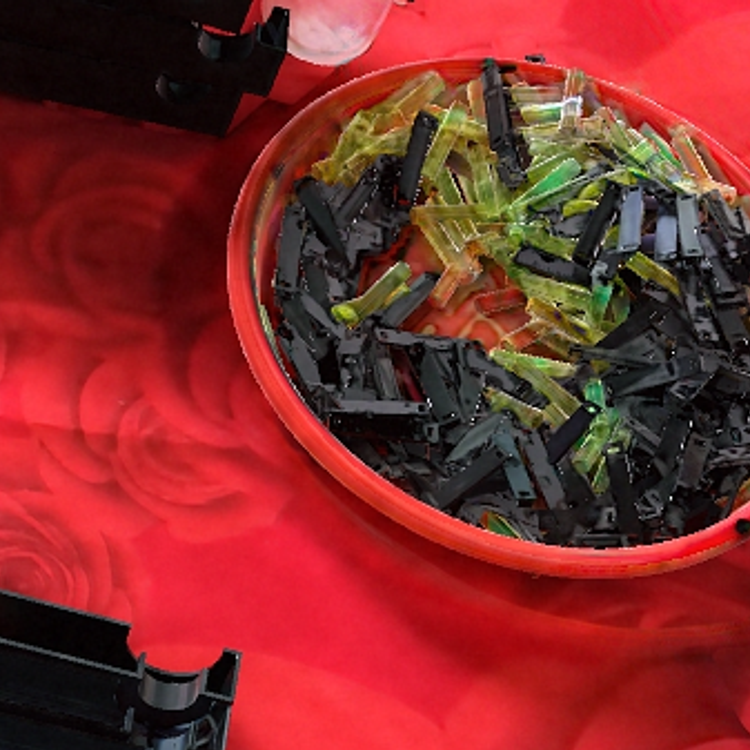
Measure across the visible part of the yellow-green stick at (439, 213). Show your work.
True size ≈ 3.4 cm
Edge pixels: (409, 215), (489, 212)
Apparent size = √((489 - 409)² + (215 - 212)²) = 80 px
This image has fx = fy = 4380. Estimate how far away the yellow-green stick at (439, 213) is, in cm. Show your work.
Depth = focal length · true size / apparent size = 4380 · 3.4 / 80 = 186.2 cm
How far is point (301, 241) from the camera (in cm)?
173.8
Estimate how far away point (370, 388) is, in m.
1.71
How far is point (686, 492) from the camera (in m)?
1.70
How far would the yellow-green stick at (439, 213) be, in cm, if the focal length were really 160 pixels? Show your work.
Depth = focal length · true size / apparent size = 160 · 3.4 / 80 = 6.8 cm
